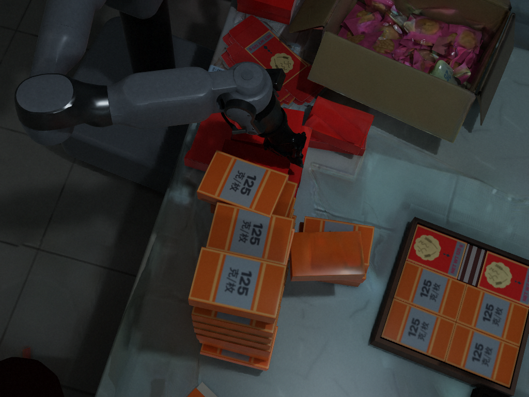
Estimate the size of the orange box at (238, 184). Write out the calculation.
Real size ≈ 15.7 cm
Edge pixels: (204, 173), (279, 199)
Size in the image = √((279 - 204)² + (199 - 173)²) = 79 px
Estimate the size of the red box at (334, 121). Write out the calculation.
Real size ≈ 15.3 cm
Edge pixels: (310, 112), (366, 135)
Size in the image = √((366 - 310)² + (135 - 112)²) = 61 px
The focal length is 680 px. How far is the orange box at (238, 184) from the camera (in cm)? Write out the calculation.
Depth = focal length · real size / size in the image = 680 · 15.7 / 79 = 135.1 cm
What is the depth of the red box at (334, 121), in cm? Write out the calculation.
Depth = focal length · real size / size in the image = 680 · 15.3 / 61 = 170.6 cm
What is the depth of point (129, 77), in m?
1.19
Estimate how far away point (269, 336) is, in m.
1.27
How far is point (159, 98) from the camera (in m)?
1.18
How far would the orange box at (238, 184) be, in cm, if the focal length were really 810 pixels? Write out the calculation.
Depth = focal length · real size / size in the image = 810 · 15.7 / 79 = 161.0 cm
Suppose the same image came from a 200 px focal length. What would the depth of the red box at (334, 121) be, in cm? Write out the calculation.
Depth = focal length · real size / size in the image = 200 · 15.3 / 61 = 50.2 cm
